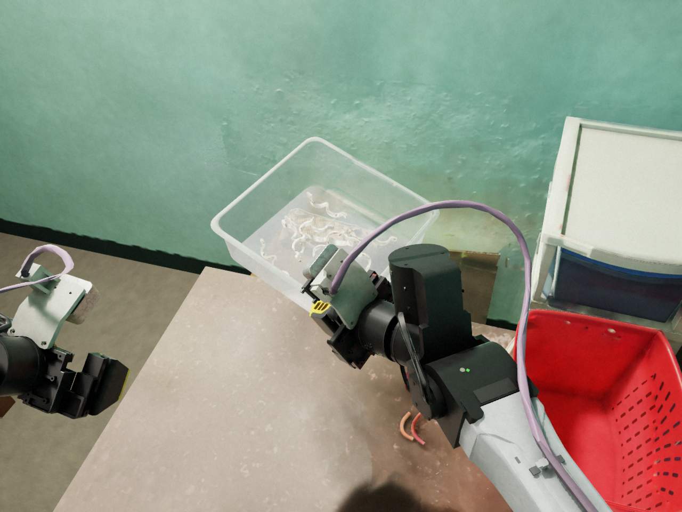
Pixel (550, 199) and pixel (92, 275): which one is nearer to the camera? pixel (550, 199)
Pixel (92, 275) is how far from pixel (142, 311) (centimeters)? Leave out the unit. 33
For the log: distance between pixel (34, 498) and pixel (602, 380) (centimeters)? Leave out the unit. 151
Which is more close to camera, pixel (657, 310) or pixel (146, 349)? pixel (657, 310)
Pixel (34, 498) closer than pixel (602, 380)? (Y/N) N.
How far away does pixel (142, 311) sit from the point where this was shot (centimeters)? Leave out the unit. 197
